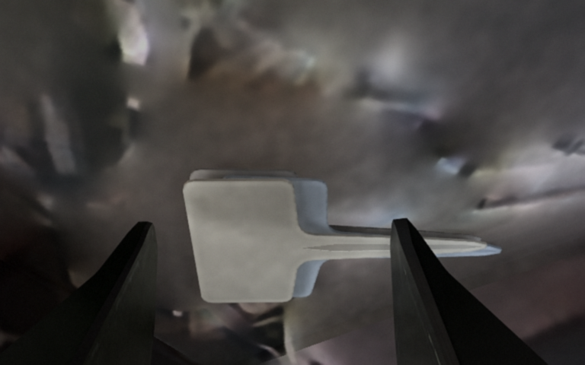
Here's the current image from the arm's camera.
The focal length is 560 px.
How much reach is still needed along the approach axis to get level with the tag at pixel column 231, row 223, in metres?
0.010 m
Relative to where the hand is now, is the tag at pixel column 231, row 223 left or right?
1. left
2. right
1. left
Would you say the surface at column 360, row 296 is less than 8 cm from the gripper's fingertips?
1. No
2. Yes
2. Yes
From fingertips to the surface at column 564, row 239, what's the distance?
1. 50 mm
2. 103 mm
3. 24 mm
2. 103 mm
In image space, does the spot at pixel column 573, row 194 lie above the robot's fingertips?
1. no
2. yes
2. yes
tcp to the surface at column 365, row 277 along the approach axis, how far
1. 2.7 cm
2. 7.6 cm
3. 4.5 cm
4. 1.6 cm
1. 2.7 cm
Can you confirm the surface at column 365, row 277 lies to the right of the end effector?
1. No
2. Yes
2. Yes
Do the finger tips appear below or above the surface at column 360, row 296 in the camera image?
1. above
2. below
1. above
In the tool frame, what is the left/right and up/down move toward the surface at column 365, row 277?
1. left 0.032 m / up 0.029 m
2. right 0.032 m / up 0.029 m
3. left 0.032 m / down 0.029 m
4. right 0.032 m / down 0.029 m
4. right 0.032 m / down 0.029 m
